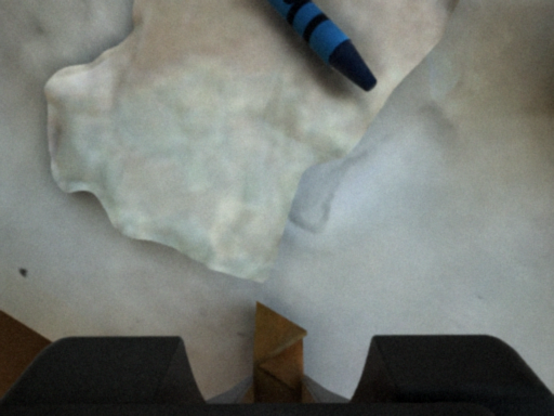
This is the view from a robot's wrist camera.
Depth to the blue crayon @ column 351, row 63, please.
approx. 3 inches

Not the pixel distance, the real one: how far is the blue crayon @ column 351, row 63 from pixel column 498, row 297?
approx. 6 inches

As seen in the photo, which lies farther from the camera: pixel column 368, row 113 or pixel column 431, row 236?
pixel column 431, row 236

What's the depth to pixel column 58, row 67?
approx. 5 inches

Which one is closer to the lens, pixel column 202, row 180 or pixel column 63, row 238, in this image?
pixel column 202, row 180

How far from pixel column 431, row 236 is pixel column 368, row 113?
approx. 3 inches

Now find how far pixel column 58, row 67 is from pixel column 63, row 238.
approx. 3 inches

